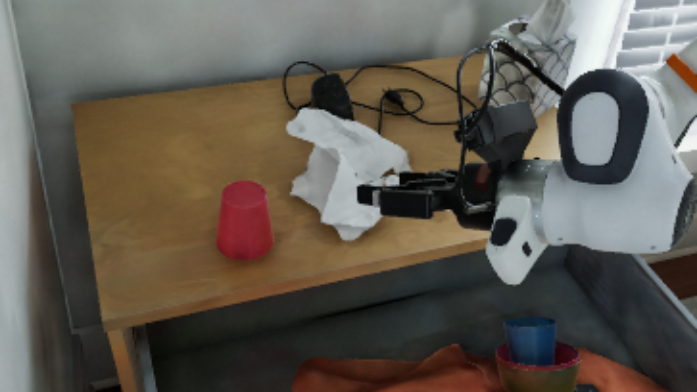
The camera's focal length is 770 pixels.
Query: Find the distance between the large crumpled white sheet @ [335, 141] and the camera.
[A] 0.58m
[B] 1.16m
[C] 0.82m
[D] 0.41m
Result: B
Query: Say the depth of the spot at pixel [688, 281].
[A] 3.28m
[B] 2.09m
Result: B
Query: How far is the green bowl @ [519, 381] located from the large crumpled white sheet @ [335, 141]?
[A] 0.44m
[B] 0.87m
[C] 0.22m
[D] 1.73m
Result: A
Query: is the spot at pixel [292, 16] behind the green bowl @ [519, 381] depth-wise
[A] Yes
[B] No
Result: A
